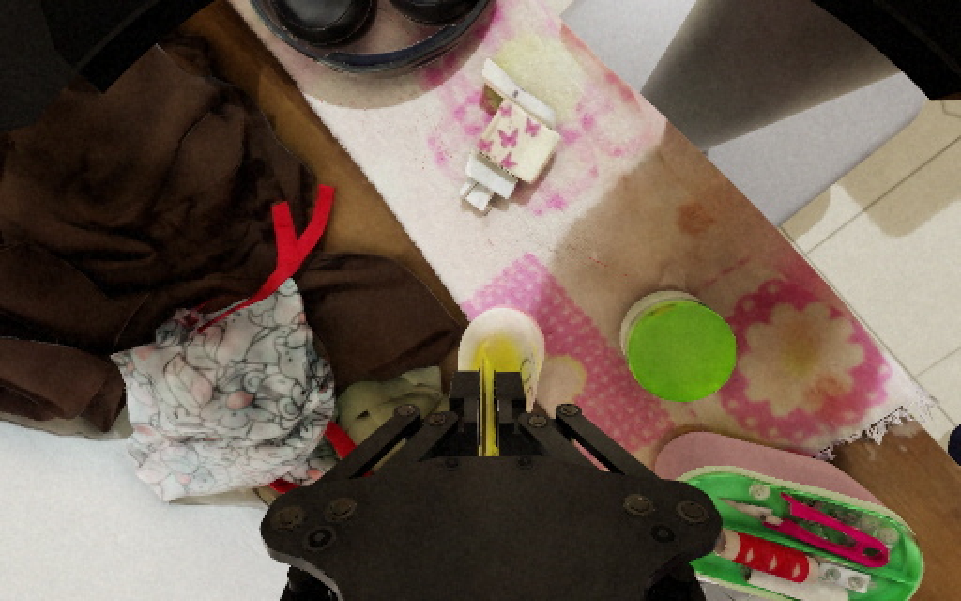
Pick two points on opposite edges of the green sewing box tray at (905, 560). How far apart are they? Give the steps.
Actual size: about 13.5 cm
Opposite edges: (702, 475), (917, 583)
Apparent size = sqrt((917 - 702)^2 + (583 - 475)^2) = 241 px
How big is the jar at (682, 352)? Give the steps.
Actual size: about 7.5 cm
Opposite edges: (634, 304), (718, 388)
Apparent size = sqrt((718 - 634)^2 + (388 - 304)^2) = 119 px
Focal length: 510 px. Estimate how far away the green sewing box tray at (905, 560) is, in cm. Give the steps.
Depth = focal length * actual size / apparent size = 510 * 13.5 / 241 = 28.6 cm
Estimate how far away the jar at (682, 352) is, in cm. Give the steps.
Depth = focal length * actual size / apparent size = 510 * 7.5 / 119 = 32.1 cm
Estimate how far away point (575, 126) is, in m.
0.352
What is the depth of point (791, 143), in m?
0.767
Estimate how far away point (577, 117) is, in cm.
35.1
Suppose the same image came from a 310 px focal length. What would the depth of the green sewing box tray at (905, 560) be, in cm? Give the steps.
Depth = focal length * actual size / apparent size = 310 * 13.5 / 241 = 17.4 cm
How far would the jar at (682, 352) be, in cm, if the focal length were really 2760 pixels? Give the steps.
Depth = focal length * actual size / apparent size = 2760 * 7.5 / 119 = 173.9 cm
